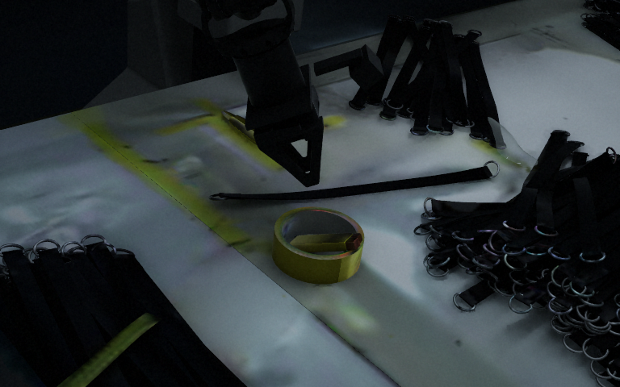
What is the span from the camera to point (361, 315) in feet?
2.658

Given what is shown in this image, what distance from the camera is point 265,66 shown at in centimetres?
79.8

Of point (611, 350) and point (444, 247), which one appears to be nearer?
point (611, 350)

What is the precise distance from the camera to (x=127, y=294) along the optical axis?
75.4 cm

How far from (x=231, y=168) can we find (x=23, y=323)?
1.164ft

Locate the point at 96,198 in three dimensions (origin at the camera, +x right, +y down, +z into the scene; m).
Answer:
(-0.230, 0.006, 0.923)

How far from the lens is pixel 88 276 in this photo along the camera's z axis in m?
0.767

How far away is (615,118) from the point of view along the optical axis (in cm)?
124.4

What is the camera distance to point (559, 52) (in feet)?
4.712

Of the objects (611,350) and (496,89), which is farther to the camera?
(496,89)

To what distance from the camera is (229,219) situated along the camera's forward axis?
3.013 feet

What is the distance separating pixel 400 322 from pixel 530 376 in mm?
127

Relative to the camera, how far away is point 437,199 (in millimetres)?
1001

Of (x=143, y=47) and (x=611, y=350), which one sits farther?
(x=143, y=47)

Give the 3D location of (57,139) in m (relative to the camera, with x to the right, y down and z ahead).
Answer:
(-0.299, -0.064, 1.017)

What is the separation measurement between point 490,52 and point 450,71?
0.173 meters

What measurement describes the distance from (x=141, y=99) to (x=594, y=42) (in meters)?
0.820
